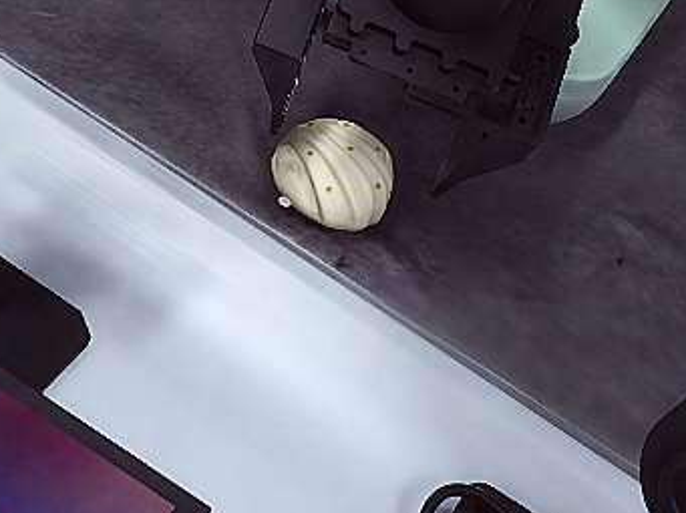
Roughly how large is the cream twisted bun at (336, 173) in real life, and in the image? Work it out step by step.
Physical span ≈ 5.6 cm
Endpoints: (277, 145), (390, 198)
Span in the image = √((390 − 277)² + (198 − 145)²) = 125 px
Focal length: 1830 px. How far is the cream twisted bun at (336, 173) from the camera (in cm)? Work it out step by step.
Distance = focal length × physical span / span in the image = 1830 × 5.6 / 125 = 82.0 cm
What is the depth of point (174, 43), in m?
0.894
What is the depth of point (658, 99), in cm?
102.4
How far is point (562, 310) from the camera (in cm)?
85.4
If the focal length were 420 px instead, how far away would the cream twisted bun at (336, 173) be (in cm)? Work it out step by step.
Distance = focal length × physical span / span in the image = 420 × 5.6 / 125 = 18.8 cm
